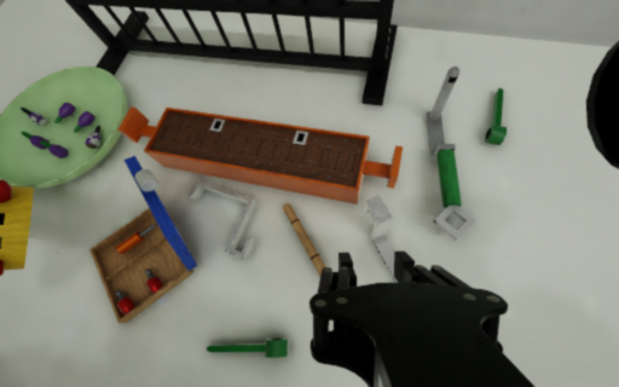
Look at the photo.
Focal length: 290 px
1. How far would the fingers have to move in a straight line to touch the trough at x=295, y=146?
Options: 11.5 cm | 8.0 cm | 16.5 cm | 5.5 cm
16.5 cm
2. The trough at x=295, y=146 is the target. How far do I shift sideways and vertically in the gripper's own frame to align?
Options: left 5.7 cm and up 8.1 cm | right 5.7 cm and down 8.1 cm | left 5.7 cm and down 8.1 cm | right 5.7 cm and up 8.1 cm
left 5.7 cm and up 8.1 cm
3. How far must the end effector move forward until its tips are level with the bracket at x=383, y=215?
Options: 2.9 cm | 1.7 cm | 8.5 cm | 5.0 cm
5.0 cm
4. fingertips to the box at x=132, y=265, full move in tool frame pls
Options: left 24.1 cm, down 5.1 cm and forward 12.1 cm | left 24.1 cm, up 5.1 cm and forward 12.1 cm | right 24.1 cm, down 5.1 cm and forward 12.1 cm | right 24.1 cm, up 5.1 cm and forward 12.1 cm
left 24.1 cm, down 5.1 cm and forward 12.1 cm
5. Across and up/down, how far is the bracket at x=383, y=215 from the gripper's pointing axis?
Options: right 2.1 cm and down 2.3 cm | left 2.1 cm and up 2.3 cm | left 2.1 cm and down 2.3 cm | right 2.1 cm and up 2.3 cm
right 2.1 cm and up 2.3 cm
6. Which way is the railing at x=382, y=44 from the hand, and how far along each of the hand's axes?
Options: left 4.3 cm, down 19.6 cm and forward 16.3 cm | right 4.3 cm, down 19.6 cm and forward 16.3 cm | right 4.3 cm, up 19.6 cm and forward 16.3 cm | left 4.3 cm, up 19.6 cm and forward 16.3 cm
right 4.3 cm, up 19.6 cm and forward 16.3 cm
